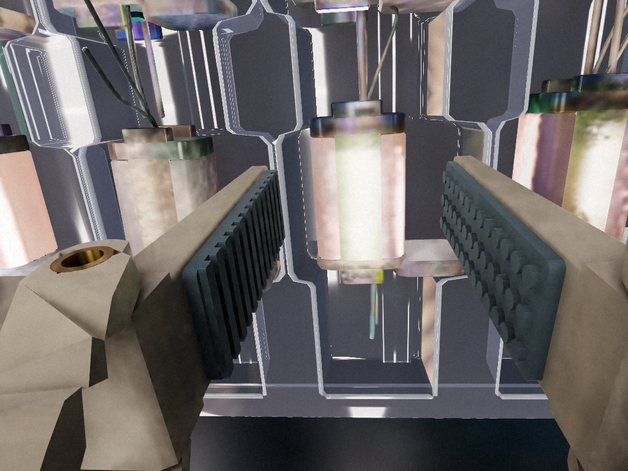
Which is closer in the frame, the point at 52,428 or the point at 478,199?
the point at 52,428

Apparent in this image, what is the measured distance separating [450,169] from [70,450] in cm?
8.7

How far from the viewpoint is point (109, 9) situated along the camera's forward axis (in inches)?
3.55

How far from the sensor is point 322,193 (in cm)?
9.9

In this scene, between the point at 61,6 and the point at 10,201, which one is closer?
the point at 61,6

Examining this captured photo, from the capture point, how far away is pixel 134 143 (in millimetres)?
100

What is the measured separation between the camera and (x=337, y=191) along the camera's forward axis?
9.8 centimetres

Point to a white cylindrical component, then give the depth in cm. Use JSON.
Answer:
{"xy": [360, 183], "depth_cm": 9.7}

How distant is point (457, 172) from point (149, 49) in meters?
0.09

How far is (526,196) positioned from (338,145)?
4.6 cm

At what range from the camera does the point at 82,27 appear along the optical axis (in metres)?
0.09

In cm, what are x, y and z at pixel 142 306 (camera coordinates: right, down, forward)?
(-1.8, 0.8, 4.1)

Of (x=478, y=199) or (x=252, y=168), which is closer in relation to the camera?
(x=478, y=199)

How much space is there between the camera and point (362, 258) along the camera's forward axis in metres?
0.10

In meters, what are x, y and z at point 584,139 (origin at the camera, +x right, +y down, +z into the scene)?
(0.064, -0.023, 0.088)

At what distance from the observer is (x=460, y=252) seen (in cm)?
8.1

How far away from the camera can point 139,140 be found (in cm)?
9.9
